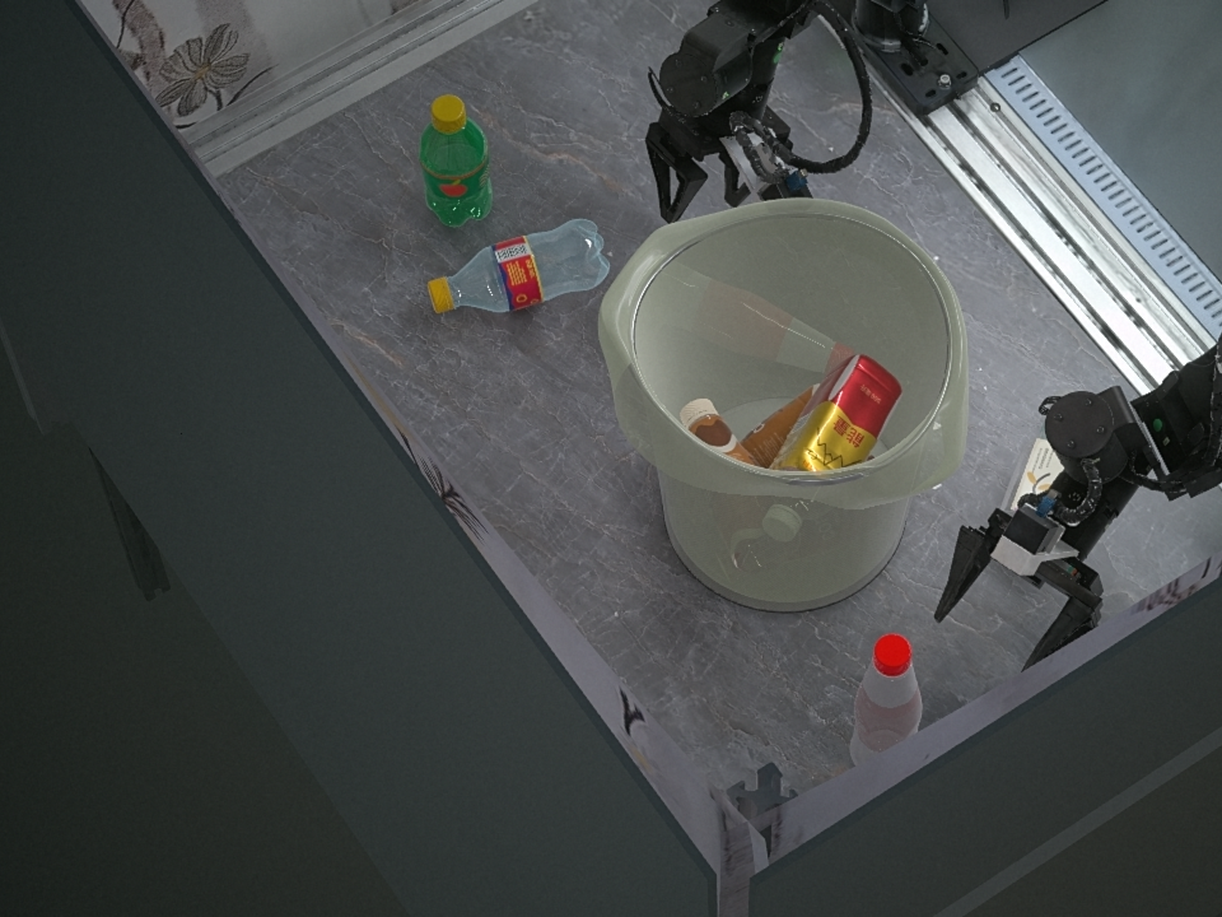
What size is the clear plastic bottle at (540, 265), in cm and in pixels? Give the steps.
Physical size ≈ 14.2 cm
Endpoints: (450, 291), (603, 248)
Size in the image = √((603 - 450)² + (291 - 248)²) = 159 px
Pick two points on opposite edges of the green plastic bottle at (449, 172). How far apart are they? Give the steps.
Physical size ≈ 6.1 cm
Endpoints: (422, 177), (490, 167)
Size in the image = √((490 - 422)² + (177 - 167)²) = 69 px
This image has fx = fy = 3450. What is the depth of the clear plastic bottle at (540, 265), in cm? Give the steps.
Distance = focal length · physical size / size in the image = 3450 · 14.2 / 159 = 308.1 cm
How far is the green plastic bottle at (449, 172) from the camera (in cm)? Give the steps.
Distance = focal length · physical size / size in the image = 3450 · 6.1 / 69 = 305.0 cm
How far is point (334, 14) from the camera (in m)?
3.272
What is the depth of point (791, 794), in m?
1.873
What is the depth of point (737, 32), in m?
2.873
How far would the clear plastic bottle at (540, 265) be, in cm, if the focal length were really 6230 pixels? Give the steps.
Distance = focal length · physical size / size in the image = 6230 · 14.2 / 159 = 556.4 cm
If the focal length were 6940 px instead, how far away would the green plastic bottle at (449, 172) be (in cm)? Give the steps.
Distance = focal length · physical size / size in the image = 6940 · 6.1 / 69 = 613.5 cm
